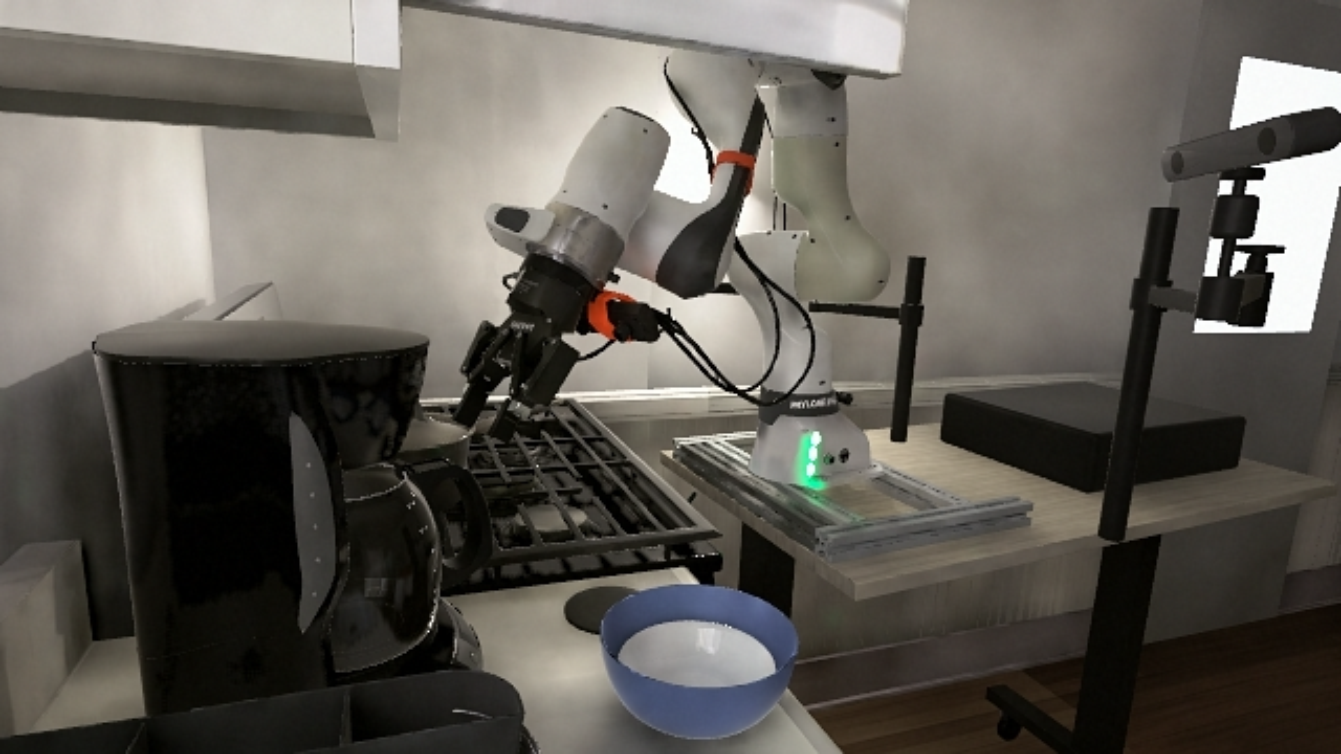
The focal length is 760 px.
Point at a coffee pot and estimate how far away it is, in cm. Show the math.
Pixel: (384, 600)
Edge pixels: (407, 651), (421, 461)
Size in the image = √((421 - 407)² + (651 - 461)²) = 191 px
Actual size ≈ 16.2 cm
Depth = focal length · actual size / size in the image = 760 · 16.2 / 191 = 64.5 cm
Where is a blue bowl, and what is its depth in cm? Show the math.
Pixel: (744, 706)
Edge pixels: (603, 661), (794, 661)
Size in the image = 794 - 603 = 191 px
Actual size ≈ 15.4 cm
Depth = focal length · actual size / size in the image = 760 · 15.4 / 191 = 61.3 cm
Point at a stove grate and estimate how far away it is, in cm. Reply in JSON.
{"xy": [497, 560], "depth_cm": 85.6}
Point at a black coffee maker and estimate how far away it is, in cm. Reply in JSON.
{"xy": [206, 426], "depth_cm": 49.7}
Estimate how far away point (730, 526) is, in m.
1.926
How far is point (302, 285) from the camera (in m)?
1.485
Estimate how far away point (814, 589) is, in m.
2.056
